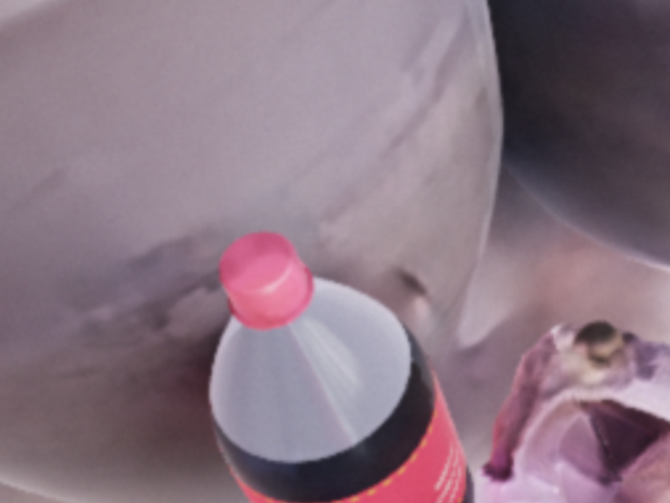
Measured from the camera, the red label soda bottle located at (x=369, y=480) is 0.688 m away.
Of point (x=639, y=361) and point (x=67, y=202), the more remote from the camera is point (x=639, y=361).
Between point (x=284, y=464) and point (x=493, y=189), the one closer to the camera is point (x=284, y=464).
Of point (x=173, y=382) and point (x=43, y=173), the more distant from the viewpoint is point (x=173, y=382).
